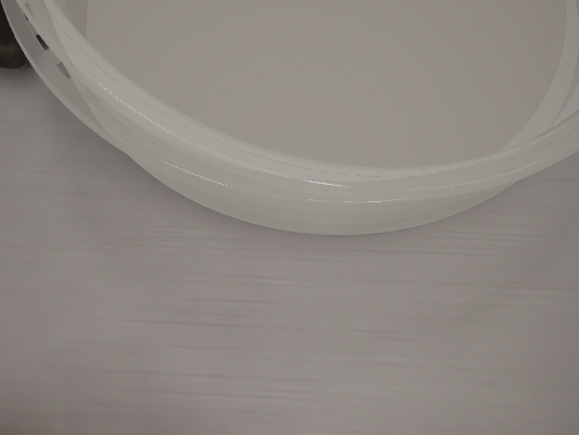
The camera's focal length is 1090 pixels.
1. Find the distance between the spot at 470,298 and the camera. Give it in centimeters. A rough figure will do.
40
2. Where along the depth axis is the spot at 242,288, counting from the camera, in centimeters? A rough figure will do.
40
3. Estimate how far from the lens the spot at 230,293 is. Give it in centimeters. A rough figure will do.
40
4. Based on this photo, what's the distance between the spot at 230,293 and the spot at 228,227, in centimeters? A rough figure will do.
3
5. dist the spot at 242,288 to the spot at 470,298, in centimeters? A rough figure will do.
8
